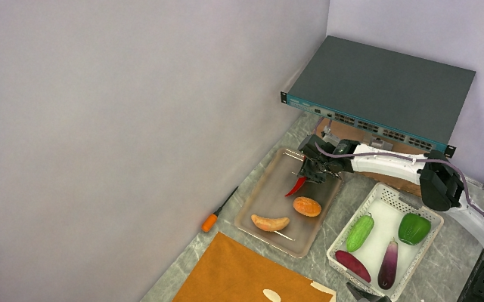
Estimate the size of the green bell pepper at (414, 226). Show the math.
Physical span ≈ 9.1 cm
Opposite edges: (406, 243), (420, 216)
Span in the image = √((420 - 406)² + (243 - 216)²) = 30 px
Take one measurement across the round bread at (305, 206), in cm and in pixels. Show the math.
Physical span ≈ 8.7 cm
Opposite edges: (294, 200), (319, 213)
Span in the image = √((319 - 294)² + (213 - 200)²) = 28 px
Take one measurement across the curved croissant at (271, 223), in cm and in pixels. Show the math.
Physical span ≈ 9.9 cm
Opposite edges: (254, 222), (286, 225)
Span in the image = √((286 - 254)² + (225 - 222)²) = 32 px
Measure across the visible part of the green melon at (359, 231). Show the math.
Physical span ≈ 5.1 cm
Opposite edges: (352, 227), (367, 237)
Span in the image = √((367 - 352)² + (237 - 227)²) = 18 px
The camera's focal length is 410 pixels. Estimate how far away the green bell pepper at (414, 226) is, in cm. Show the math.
Depth = focal length × physical span / span in the image = 410 × 9.1 / 30 = 124.4 cm
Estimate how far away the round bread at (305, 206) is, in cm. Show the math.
Depth = focal length × physical span / span in the image = 410 × 8.7 / 28 = 127.4 cm
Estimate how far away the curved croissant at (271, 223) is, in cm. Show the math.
Depth = focal length × physical span / span in the image = 410 × 9.9 / 32 = 126.8 cm
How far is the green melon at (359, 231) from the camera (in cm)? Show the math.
Depth = focal length × physical span / span in the image = 410 × 5.1 / 18 = 116.2 cm
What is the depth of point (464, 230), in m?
1.230
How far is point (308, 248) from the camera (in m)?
1.222
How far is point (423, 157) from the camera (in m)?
0.986
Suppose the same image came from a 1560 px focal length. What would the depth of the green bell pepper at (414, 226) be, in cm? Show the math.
Depth = focal length × physical span / span in the image = 1560 × 9.1 / 30 = 473.2 cm
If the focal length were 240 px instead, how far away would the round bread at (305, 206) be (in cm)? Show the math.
Depth = focal length × physical span / span in the image = 240 × 8.7 / 28 = 74.6 cm
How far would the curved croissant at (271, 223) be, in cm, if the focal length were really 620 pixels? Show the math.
Depth = focal length × physical span / span in the image = 620 × 9.9 / 32 = 191.8 cm
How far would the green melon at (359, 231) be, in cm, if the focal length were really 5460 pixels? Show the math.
Depth = focal length × physical span / span in the image = 5460 × 5.1 / 18 = 1547.0 cm
